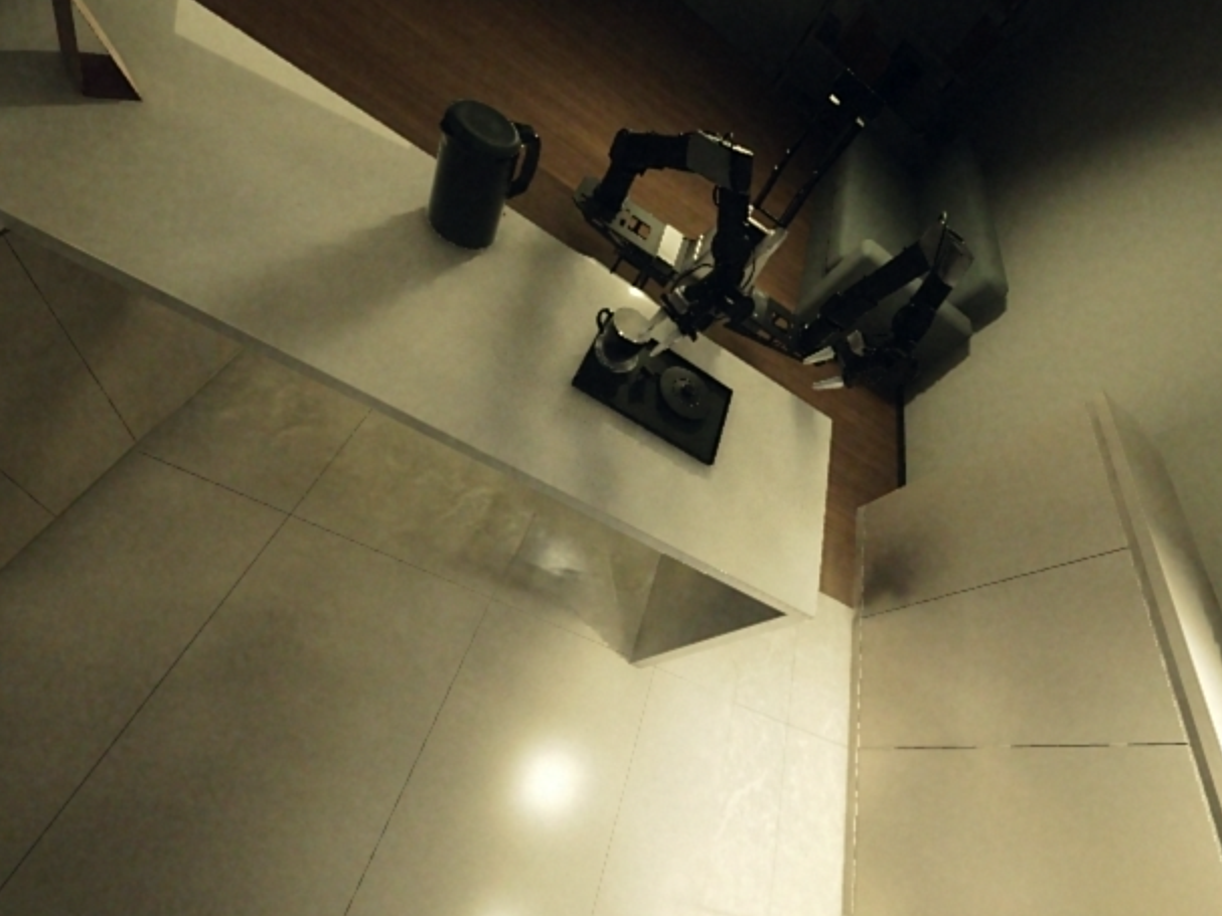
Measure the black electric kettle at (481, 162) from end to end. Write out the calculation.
Real span ~ 25.3 cm
Endpoints: (450, 241), (501, 113)
Apparent span = sqrt((501 - 450)**2 + (241 - 113)**2) = 138 px
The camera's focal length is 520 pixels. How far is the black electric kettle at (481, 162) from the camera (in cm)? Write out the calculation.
Depth = focal length * real span / apparent span = 520 * 25.3 / 138 = 95.3 cm
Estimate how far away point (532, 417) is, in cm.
100.1
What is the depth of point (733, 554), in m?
1.110
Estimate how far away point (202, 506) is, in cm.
138.8
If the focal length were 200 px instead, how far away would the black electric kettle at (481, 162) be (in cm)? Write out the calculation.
Depth = focal length * real span / apparent span = 200 * 25.3 / 138 = 36.7 cm
